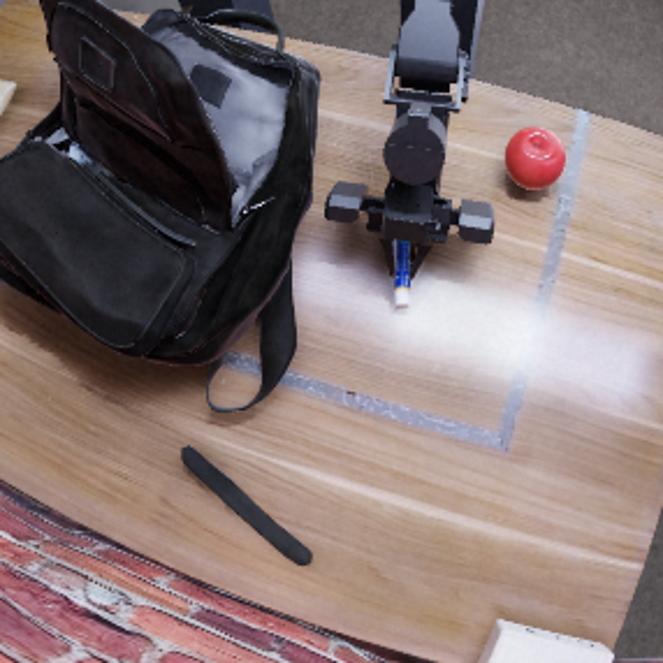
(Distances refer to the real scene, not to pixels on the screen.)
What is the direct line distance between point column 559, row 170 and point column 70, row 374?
Roughly 67.0 cm.

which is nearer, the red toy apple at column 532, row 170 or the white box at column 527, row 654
The white box.

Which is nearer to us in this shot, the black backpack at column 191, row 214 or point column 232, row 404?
The black backpack at column 191, row 214.

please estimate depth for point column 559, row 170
Roughly 69.4 cm.

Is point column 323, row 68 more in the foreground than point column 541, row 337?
No.

